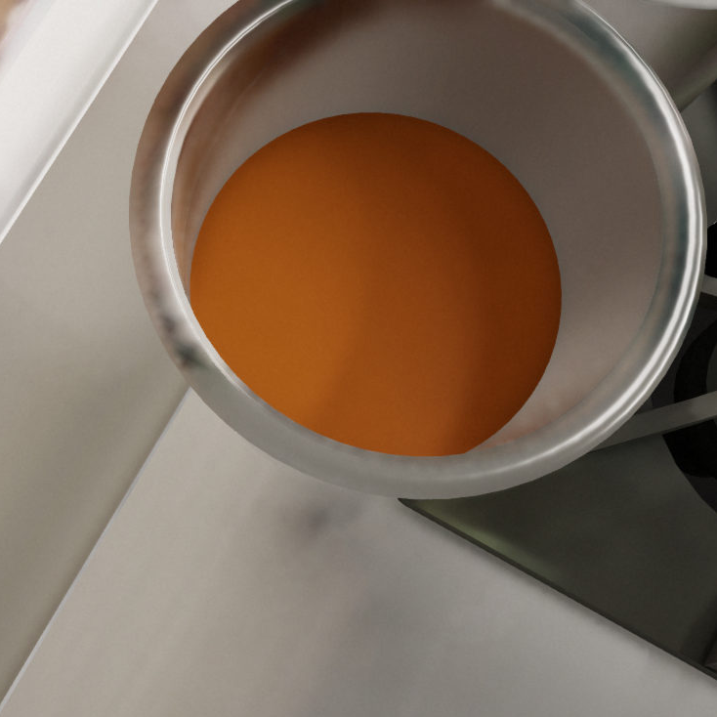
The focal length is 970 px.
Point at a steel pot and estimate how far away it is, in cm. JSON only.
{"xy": [345, 193], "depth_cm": 45.1}
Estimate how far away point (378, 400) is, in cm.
43.4
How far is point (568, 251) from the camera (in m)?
0.434
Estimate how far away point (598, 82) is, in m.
0.358
